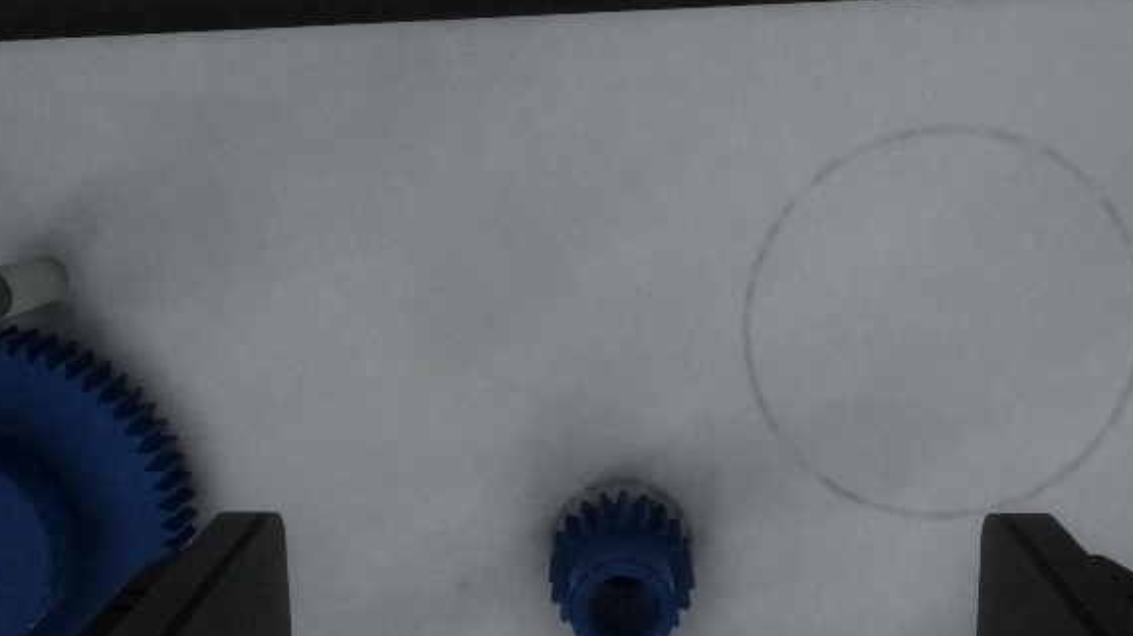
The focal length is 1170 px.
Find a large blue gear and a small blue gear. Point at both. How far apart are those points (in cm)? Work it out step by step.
Large blue gear: at (36, 464), depth ~ 17.6 cm
Small blue gear: at (638, 611), depth ~ 17.8 cm
Offset in the image plane ~ 9.4 cm
Depth offset = 17.8 - 17.6 = 0.2 cm
Total distance = sqrt(offset in the image plane**2 + depth offset**2) = sqrt(9.4**2 + 0.2**2) = 9.4 cm
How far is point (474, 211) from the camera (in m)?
0.182
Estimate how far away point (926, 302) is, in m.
0.181
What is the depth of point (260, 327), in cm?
18.6
